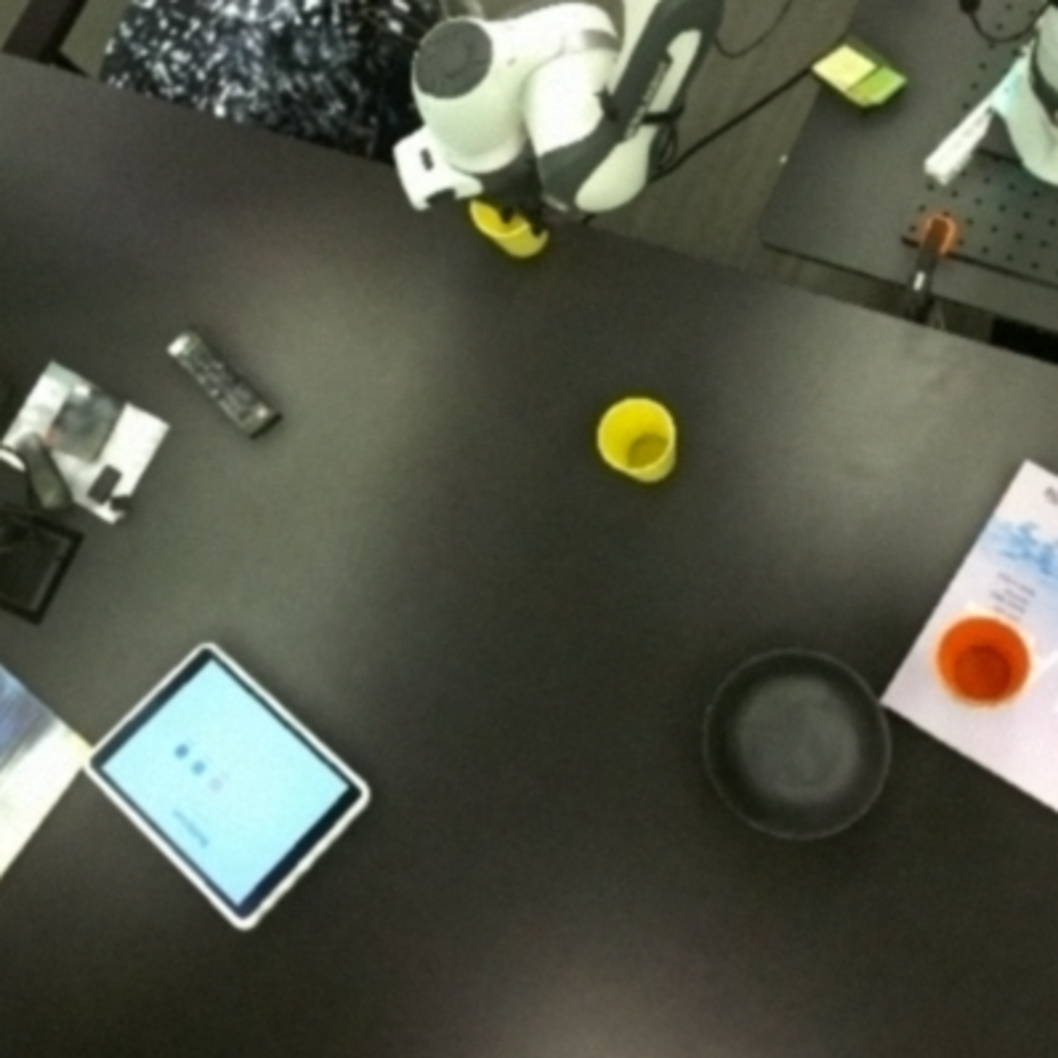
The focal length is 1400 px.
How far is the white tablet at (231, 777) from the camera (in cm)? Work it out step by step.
Real size ≈ 18.6 cm
Endpoints: (159, 850), (292, 717)
Size in pixels = √((292 − 159)² + (850 − 717)²) = 188 px
Distance = focal length × real size ÷ size in pixels = 1400 × 18.6 ÷ 188 = 138.5 cm
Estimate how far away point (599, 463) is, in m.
1.513
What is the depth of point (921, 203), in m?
1.470
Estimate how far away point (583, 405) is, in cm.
153.8
